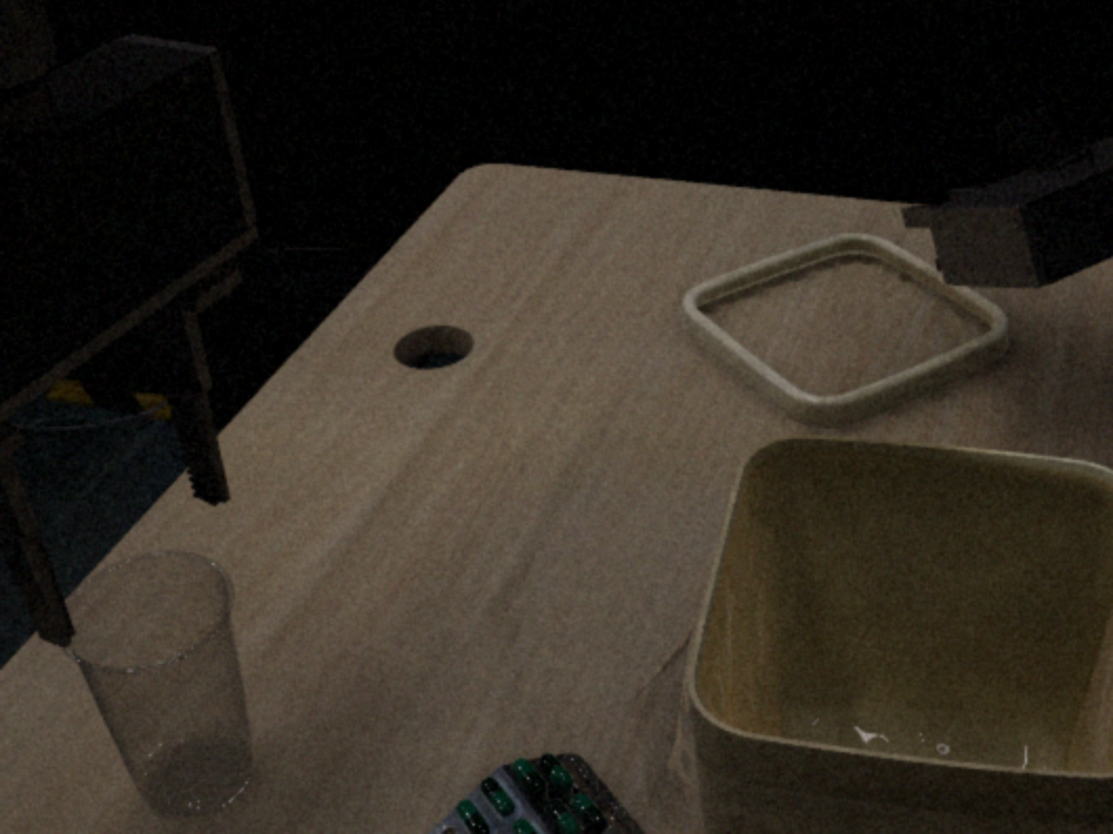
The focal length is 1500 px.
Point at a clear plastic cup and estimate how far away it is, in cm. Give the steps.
Location: (137, 618)
Edge pixels: (140, 554), (173, 816)
Span in the image = √((173 − 140)² + (816 − 554)²) = 264 px
Actual span ≈ 11.0 cm
Distance = focal length × actual span ÷ span in the image = 1500 × 11.0 ÷ 264 = 62.5 cm
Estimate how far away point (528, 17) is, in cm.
189.1
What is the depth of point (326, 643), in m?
0.72
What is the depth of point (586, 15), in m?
1.86
